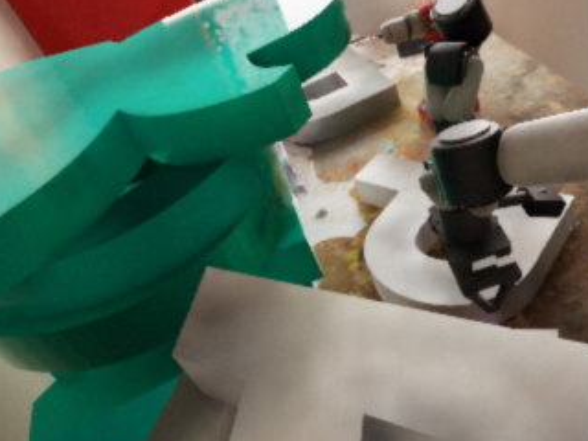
Please tell me the depth of the green letter at (129, 327) as seen from the camera.
Options: 463mm | 732mm
463mm

Judging by depth only, is the spot at (146, 90) nearer to the viewer than the spot at (188, 434)?
Options: No | Yes
No

Is the spot at (162, 291) further away from the camera than the spot at (508, 4)?
Options: Yes | No
No

Tell me the distance from the viewpoint to the spot at (258, 76).
Options: 447mm | 895mm
447mm

how far away is the spot at (508, 4) from the green letter at (129, 327)
Options: 7495mm | 2371mm | 1333mm | 4215mm
1333mm

The spot at (258, 76) and the spot at (146, 90): distance?
Options: 29mm | 45mm | 70mm | 109mm
109mm

Give me the range from the camera to the spot at (320, 322).
Options: 168mm | 363mm | 78mm | 36mm
363mm

Depth to the spot at (90, 140), please.
Options: 106mm | 51mm | 456mm | 220mm
456mm

